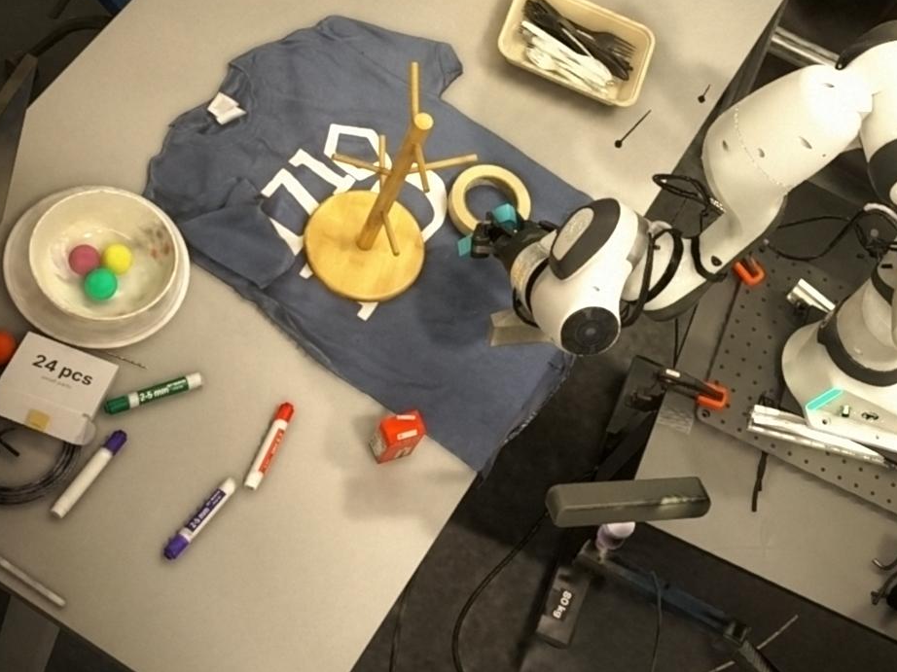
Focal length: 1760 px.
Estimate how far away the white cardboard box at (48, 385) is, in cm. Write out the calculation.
True span ≈ 12.0 cm
Opposite edges: (5, 369), (100, 406)
Apparent span = sqrt((100 - 5)^2 + (406 - 369)^2) = 102 px
Distance = focal length * true span / apparent span = 1760 * 12.0 / 102 = 207.1 cm
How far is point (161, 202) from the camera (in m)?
2.309
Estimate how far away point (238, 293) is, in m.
2.289
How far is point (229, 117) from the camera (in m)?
2.393
